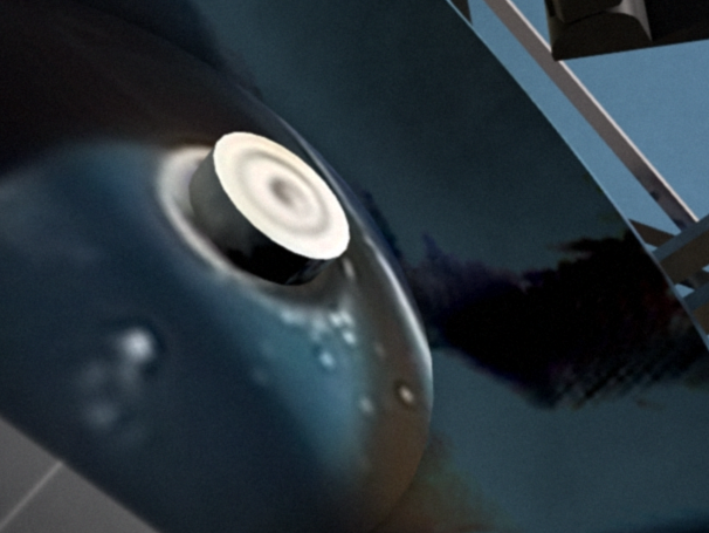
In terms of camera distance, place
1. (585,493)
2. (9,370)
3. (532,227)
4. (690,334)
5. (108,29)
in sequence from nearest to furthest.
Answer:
(9,370), (585,493), (690,334), (108,29), (532,227)

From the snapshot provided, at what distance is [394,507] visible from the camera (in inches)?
4.56

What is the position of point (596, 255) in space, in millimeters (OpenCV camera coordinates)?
(74, -3, 160)

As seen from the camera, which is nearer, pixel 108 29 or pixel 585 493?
pixel 585 493

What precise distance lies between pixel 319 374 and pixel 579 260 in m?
0.090

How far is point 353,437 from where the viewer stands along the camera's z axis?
0.120 metres

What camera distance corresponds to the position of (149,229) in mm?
118

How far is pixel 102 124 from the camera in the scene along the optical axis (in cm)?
12.8

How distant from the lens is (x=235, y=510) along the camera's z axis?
0.092 m

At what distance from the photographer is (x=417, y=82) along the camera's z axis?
196mm

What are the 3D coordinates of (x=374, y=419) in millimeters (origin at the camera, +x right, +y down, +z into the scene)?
(5, 37, 128)

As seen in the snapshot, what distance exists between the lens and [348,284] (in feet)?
0.514

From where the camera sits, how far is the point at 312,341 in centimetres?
13.1

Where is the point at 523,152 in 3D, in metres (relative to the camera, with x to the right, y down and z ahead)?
(0.059, -0.040, 0.184)

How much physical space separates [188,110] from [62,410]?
0.098m

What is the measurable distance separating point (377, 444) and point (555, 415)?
0.154ft

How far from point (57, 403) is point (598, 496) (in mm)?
97

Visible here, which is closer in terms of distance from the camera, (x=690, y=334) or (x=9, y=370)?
(x=9, y=370)

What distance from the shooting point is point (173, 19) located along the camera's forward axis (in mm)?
171

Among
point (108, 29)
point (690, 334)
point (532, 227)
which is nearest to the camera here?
point (690, 334)

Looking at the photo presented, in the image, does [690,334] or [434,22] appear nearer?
[690,334]

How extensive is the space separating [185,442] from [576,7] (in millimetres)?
618

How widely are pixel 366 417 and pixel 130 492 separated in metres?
0.058
